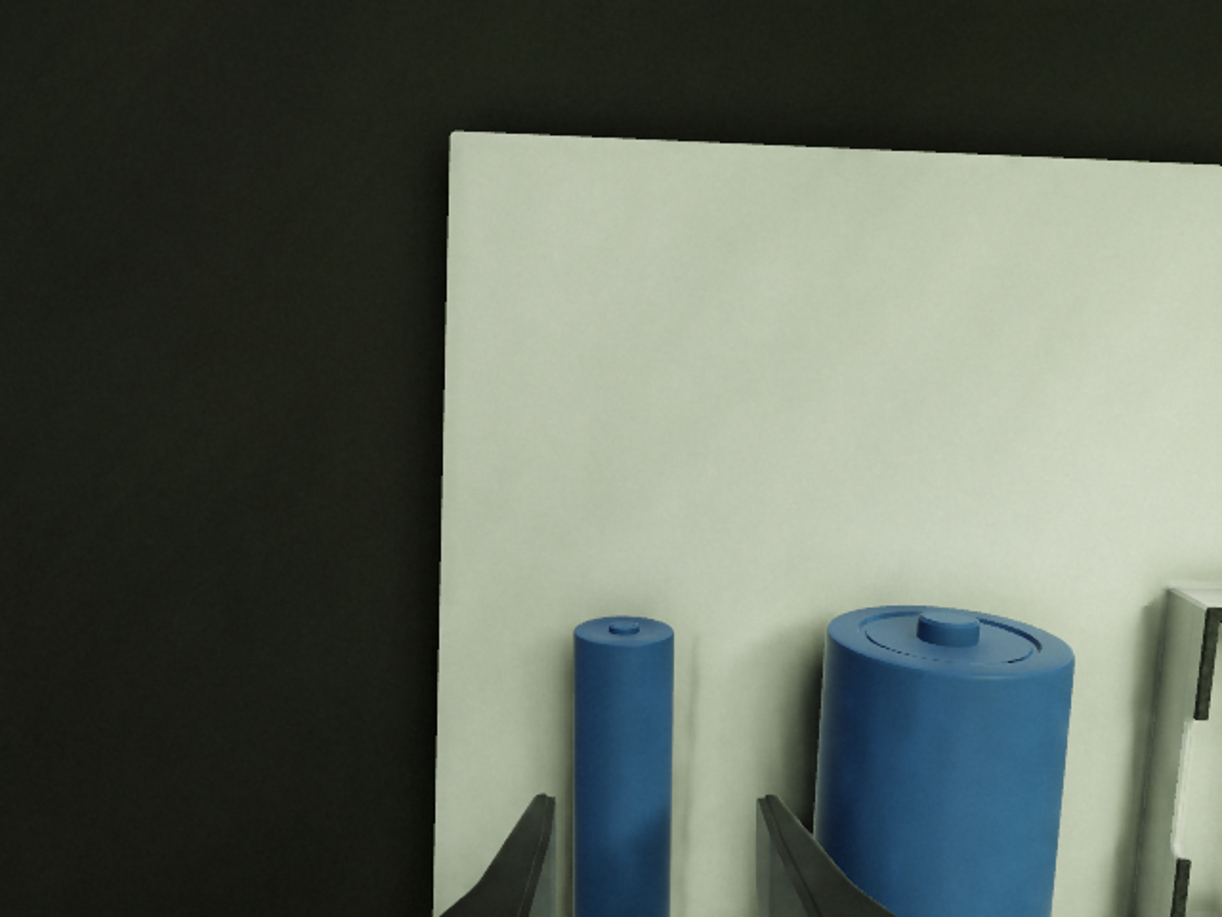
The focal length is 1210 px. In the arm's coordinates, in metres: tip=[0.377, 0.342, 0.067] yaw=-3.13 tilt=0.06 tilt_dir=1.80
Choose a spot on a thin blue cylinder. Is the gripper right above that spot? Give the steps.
Thin blue cylinder: pixel (627, 780)
Going straight down, the gripper lands at: (652, 803)
Error right in the image ≈ -0.004 m
Error up in the image ≈ 0.004 m
Image right, in the arm's axes = (cos(yaw), sin(yaw)) = (cos(-3.13), sin(-3.13)) = (-1.000, -0.012)
Image up, in the arm's axes = (-sin(yaw), cos(yaw)) = (0.012, -1.000)
Move = error right * image right + error up * image up = -0.004 * (-1.000, -0.012) + 0.004 * (0.012, -1.000) = (0.004, -0.004) m
Target = tip + move = (0.377, 0.342) + (0.004, -0.004) = (0.381, 0.338) m
Length of the move = sqrt(0.004^2 + (-0.004)^2) = 0.006 m
Lined up (within 0.02 m)? 0.006 < 0.02, so yes
